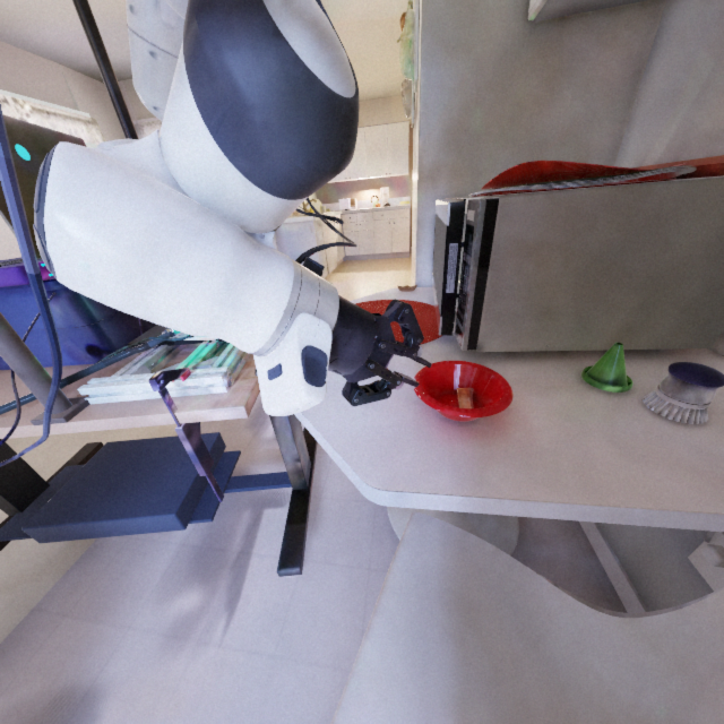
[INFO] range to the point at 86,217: 5.2 inches
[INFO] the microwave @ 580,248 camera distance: 17.9 inches
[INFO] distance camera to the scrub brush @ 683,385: 15.3 inches
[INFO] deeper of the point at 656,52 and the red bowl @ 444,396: the point at 656,52
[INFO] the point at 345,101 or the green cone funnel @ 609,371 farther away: the green cone funnel @ 609,371
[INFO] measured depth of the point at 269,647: 29.4 inches
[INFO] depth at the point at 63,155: 5.2 inches
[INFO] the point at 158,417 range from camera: 19.5 inches
